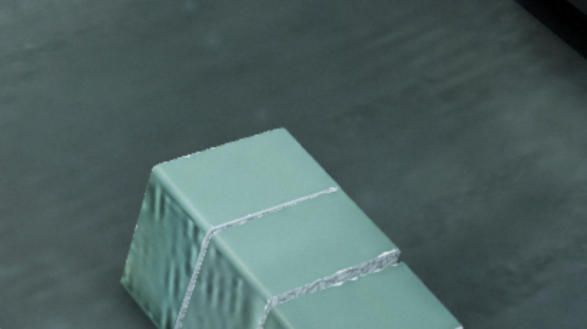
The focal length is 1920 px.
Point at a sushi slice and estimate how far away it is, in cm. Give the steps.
Position in the image: (161, 243)
Opposite edges: (126, 290), (291, 136)
Span in pixels = √((291 - 126)² + (290 - 136)²) = 226 px
Physical span ≈ 5.1 cm
Depth = focal length · physical span / span in pixels = 1920 · 5.1 / 226 = 43.3 cm
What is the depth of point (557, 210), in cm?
50.0
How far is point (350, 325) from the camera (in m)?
0.392
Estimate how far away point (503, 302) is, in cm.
46.8
